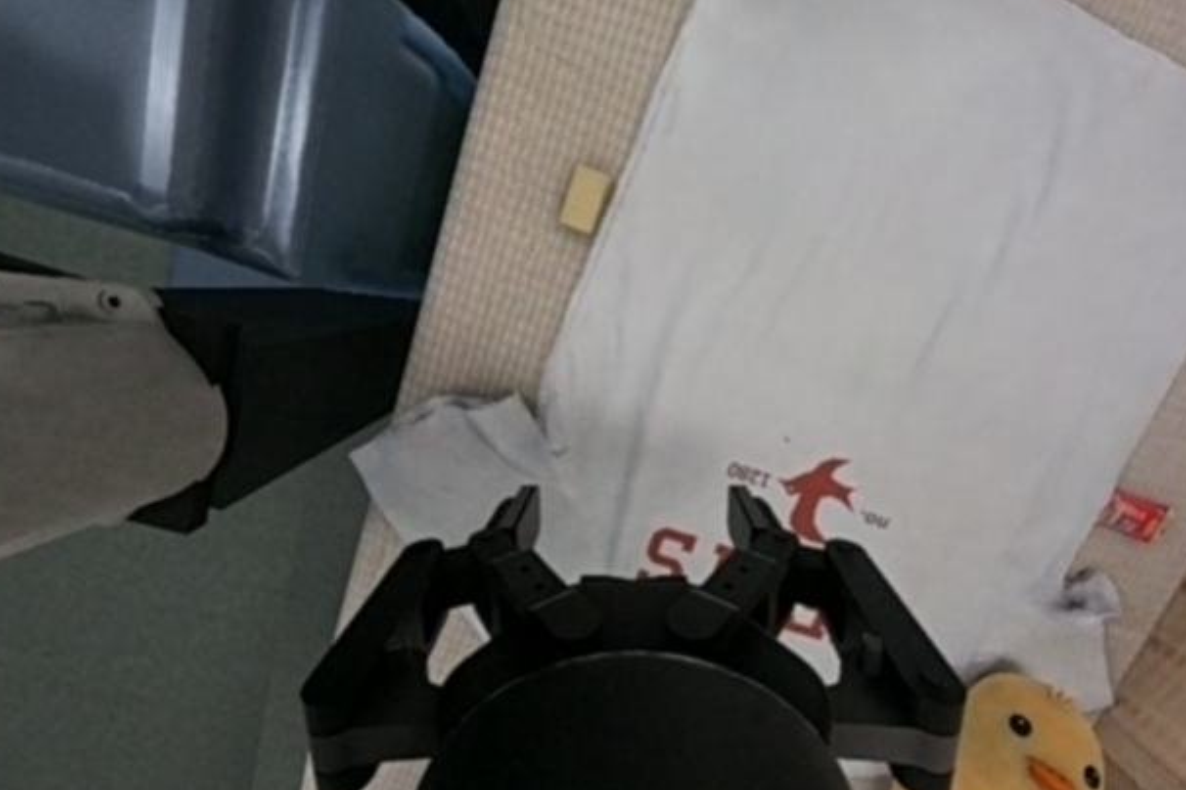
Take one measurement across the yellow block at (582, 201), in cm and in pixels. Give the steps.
True span ≈ 4.3 cm
Edges: (573, 230), (593, 170)
Span in the image = √((593 - 573)² + (230 - 170)²) = 63 px
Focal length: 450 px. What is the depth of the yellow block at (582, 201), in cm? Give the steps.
Distance = focal length · true span / span in the image = 450 · 4.3 / 63 = 30.7 cm
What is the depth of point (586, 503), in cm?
37.5
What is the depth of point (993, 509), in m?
0.392
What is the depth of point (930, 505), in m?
0.389
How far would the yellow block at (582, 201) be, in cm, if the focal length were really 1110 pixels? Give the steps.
Distance = focal length · true span / span in the image = 1110 · 4.3 / 63 = 75.8 cm
